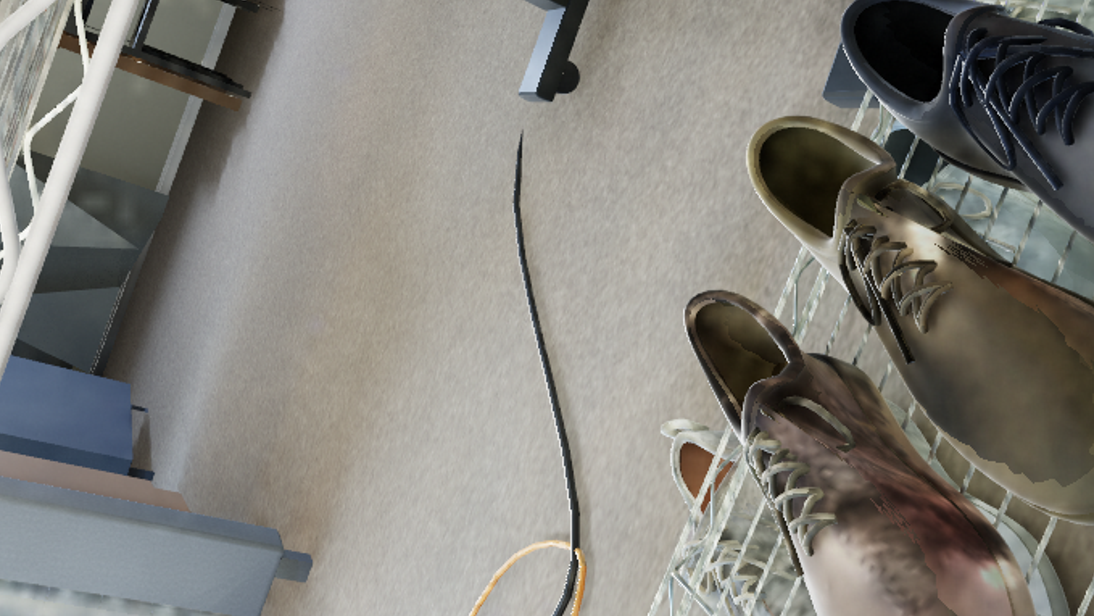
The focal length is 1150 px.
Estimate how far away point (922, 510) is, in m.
0.52
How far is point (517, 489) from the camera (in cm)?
137.2
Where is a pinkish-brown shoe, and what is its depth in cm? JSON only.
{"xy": [951, 607], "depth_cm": 48.4}
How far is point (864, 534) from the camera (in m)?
0.51
